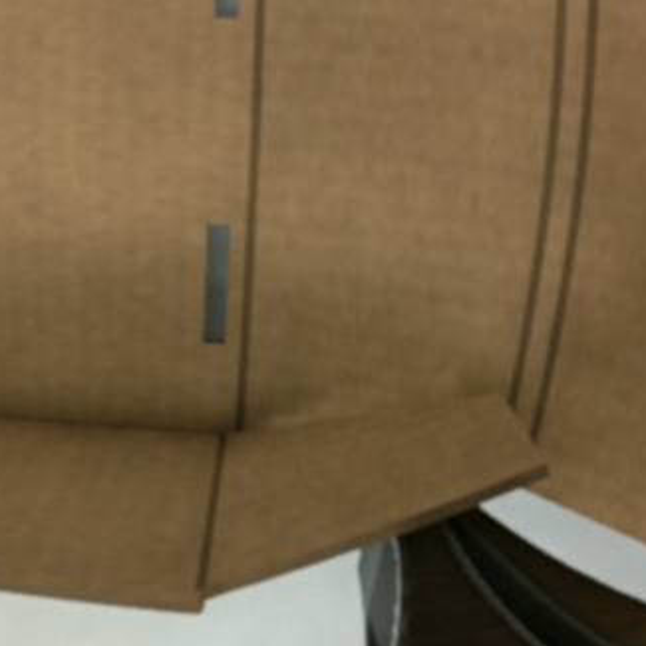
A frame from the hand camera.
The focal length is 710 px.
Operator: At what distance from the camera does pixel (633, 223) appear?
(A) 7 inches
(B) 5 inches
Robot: B
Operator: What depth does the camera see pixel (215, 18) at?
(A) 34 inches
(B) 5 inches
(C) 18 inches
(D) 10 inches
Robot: B
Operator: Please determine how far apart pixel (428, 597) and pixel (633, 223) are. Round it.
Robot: 3 inches
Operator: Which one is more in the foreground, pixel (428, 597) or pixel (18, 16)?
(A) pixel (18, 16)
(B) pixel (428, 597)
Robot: B
